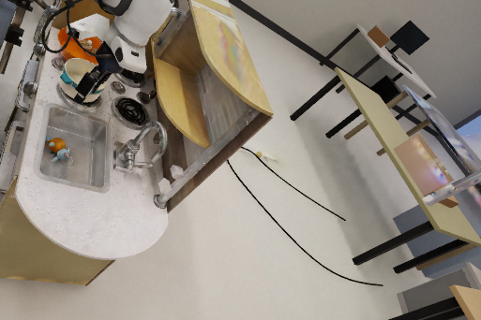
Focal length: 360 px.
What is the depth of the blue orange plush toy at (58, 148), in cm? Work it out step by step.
Real span ≈ 6.1 cm
Endpoints: (56, 137), (61, 159)
Span in the image = √((61 - 56)² + (159 - 137)²) = 23 px
Depth = focal length × real span / span in the image = 360 × 6.1 / 23 = 95.5 cm
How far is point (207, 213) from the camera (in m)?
1.922
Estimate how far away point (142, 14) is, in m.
0.735
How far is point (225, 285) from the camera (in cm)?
169.1
